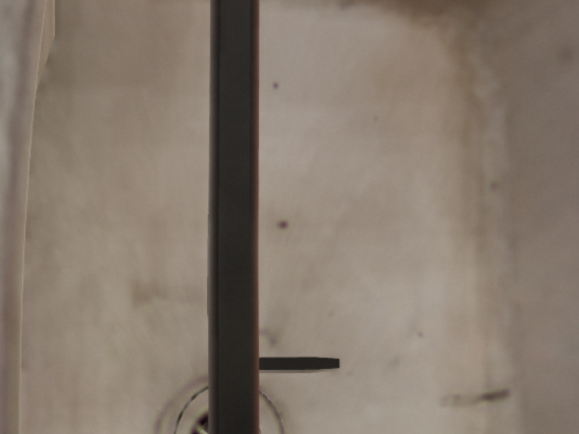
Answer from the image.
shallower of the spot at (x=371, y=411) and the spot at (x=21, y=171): the spot at (x=21, y=171)
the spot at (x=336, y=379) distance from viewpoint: 54 centimetres
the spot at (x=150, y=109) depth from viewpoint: 52 centimetres
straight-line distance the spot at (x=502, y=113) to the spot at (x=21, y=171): 31 centimetres
